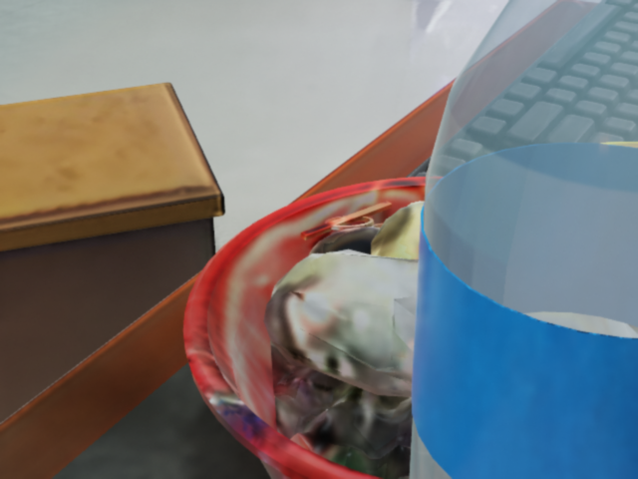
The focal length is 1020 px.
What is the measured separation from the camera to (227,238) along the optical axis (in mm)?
1508

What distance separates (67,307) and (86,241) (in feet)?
0.251

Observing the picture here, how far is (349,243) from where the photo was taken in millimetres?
354

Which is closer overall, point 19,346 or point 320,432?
point 320,432

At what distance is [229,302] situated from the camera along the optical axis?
0.347m

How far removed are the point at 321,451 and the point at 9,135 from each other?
881 mm

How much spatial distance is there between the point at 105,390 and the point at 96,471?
42 millimetres

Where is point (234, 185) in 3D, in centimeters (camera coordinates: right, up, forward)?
(-13.5, 8.7, 164.6)

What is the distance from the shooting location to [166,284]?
1.023 metres

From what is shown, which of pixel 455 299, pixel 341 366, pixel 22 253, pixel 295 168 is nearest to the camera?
pixel 455 299

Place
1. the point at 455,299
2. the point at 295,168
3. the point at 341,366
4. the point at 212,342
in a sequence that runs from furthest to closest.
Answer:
the point at 295,168 > the point at 212,342 > the point at 341,366 > the point at 455,299

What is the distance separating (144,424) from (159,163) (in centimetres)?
69.5

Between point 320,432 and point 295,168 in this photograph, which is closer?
point 320,432

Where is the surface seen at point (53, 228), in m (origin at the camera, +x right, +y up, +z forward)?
(-0.244, 0.011, 0.940)

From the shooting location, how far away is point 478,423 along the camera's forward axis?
166mm

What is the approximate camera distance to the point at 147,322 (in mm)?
417

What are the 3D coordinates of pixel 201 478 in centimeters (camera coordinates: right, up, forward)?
(-3.9, -8.0, 34.2)

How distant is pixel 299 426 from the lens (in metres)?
0.318

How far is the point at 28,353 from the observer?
101.6 centimetres

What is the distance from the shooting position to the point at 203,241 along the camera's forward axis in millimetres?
1009

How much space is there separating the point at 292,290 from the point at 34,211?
70.5 cm

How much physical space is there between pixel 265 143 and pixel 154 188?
79.2cm

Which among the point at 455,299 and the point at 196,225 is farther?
the point at 196,225
